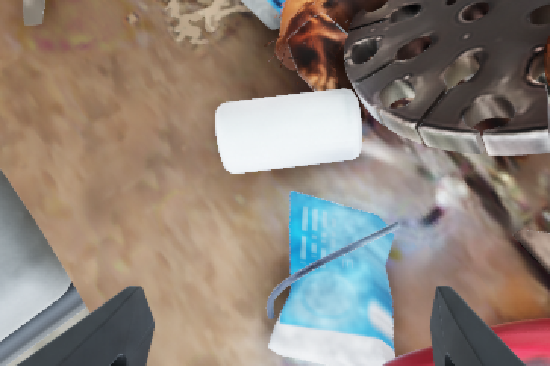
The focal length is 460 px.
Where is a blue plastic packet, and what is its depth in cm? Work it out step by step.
Position in the image: (314, 315)
Endpoints: (323, 364), (356, 208)
Apparent size = √((356 - 323)² + (364 - 208)²) = 159 px
Actual size ≈ 5.9 cm
Depth = focal length × actual size / apparent size = 460 × 5.9 / 159 = 17.1 cm
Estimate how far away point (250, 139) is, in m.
0.164
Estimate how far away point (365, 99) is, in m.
0.150
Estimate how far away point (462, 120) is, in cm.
12.5
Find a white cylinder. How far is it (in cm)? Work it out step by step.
Position in the image: (259, 142)
Endpoints: (216, 139), (360, 122)
Apparent size = √((360 - 216)² + (139 - 122)²) = 145 px
Actual size ≈ 5.2 cm
Depth = focal length × actual size / apparent size = 460 × 5.2 / 145 = 16.5 cm
